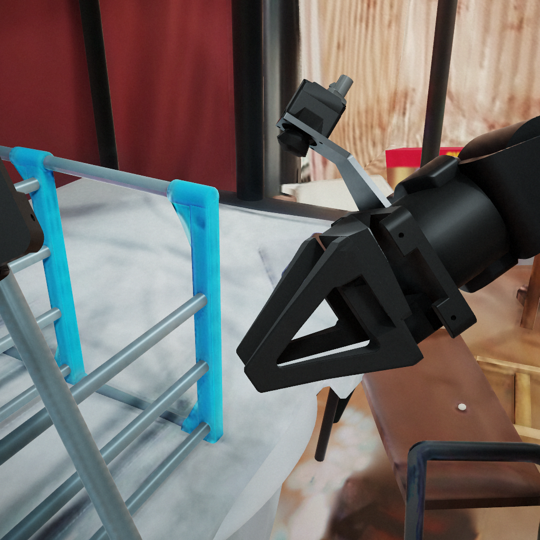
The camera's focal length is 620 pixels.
What's the depth to the rack at (x=55, y=404)? Answer in centimeters. 27.7 cm
Which is the closer of the two, the point at (x=514, y=391) or the point at (x=502, y=170)? the point at (x=502, y=170)
depth from camera for the point at (x=304, y=104)
Answer in centimeters. 30.3 cm
How far is the point at (x=483, y=493) from me, looking through this camera? Answer in centimeters. 65.2 cm
Is the point at (x=327, y=114) less than 20 cm away from where the picture was taken? Reply YES or NO. NO
